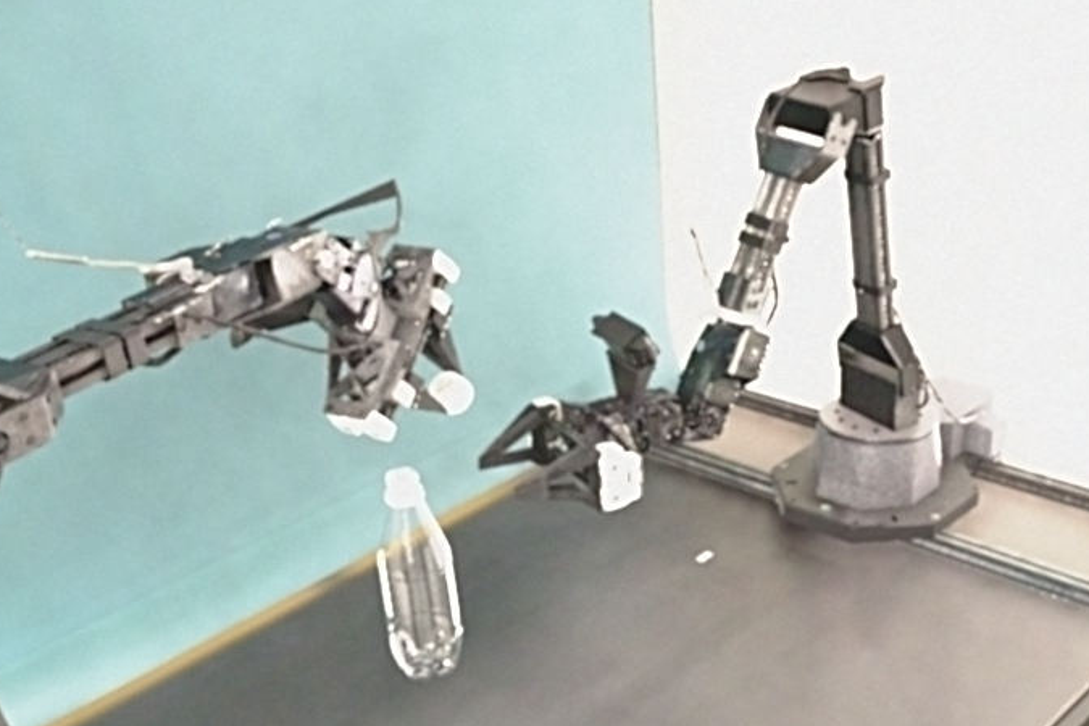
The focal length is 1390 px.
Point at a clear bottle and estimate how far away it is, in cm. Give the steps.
Location: (415, 597)
Opposite edges: (400, 469), (431, 674)
Size in the image = sqrt((431 - 400)^2 + (674 - 469)^2) = 207 px
True size: about 19.6 cm
Distance from the camera = focal length * true size / size in the image = 1390 * 19.6 / 207 = 131.6 cm
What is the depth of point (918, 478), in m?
1.45
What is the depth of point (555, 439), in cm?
133.0
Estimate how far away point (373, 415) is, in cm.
105.6
